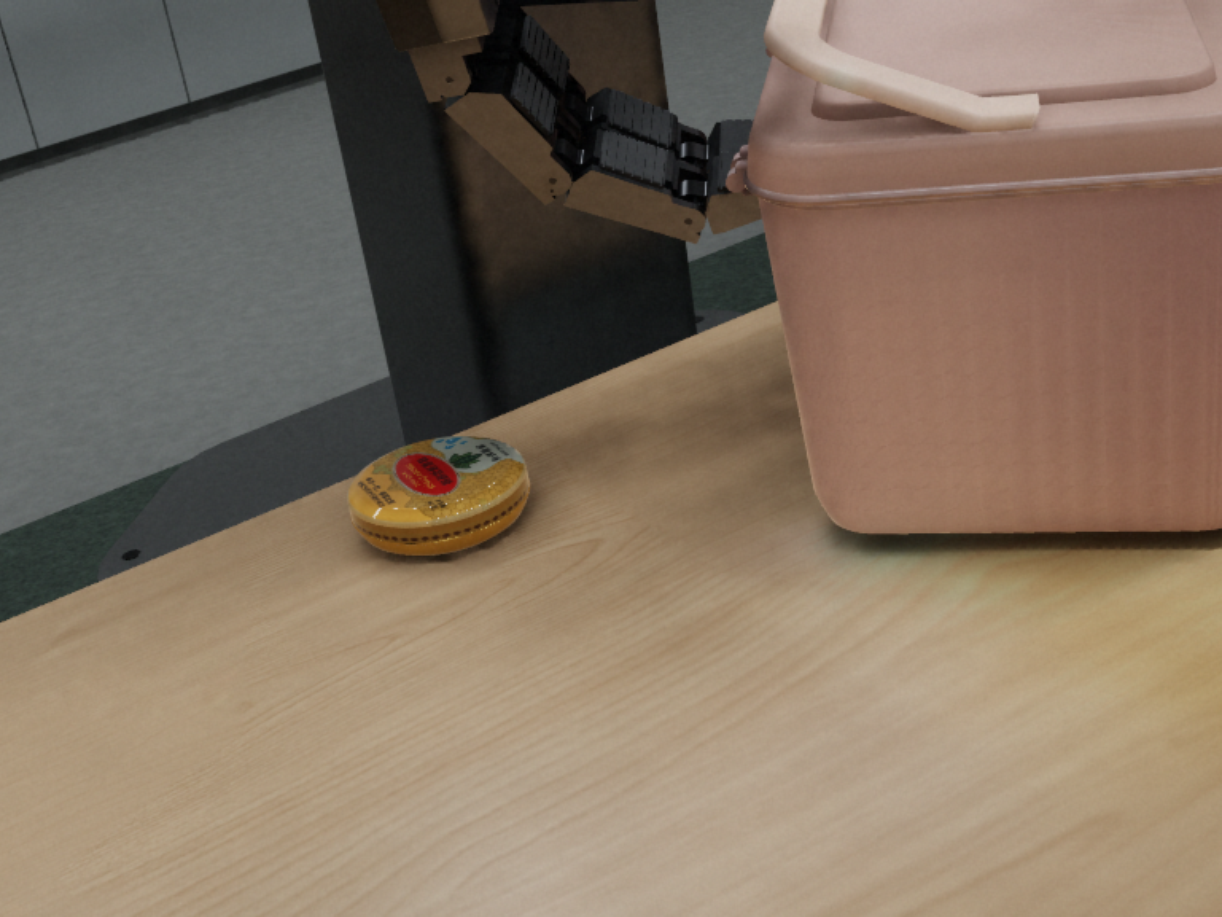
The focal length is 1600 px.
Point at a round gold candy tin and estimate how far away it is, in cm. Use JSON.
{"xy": [427, 479], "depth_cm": 62.5}
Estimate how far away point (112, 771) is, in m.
0.526
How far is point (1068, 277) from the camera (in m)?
0.483
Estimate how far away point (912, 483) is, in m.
0.534
